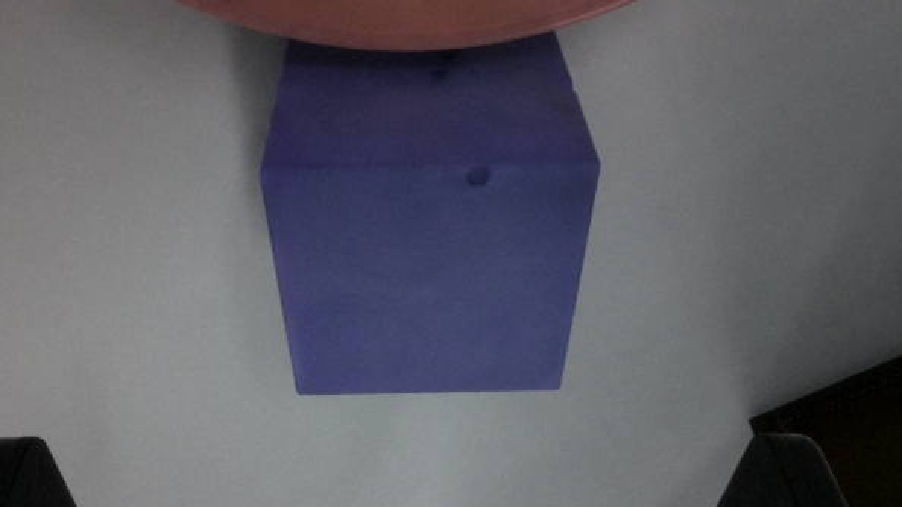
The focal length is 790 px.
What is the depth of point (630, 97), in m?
0.19
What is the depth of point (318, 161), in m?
0.14
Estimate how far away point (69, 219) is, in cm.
21.6
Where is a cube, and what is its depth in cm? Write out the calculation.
Position in the image: (476, 245)
Endpoints: (267, 218), (593, 209)
Size in pixels = √((593 − 267)² + (218 − 209)²) = 326 px
Actual size ≈ 5.8 cm
Distance = focal length × actual size / size in pixels = 790 × 5.8 / 326 = 14.1 cm
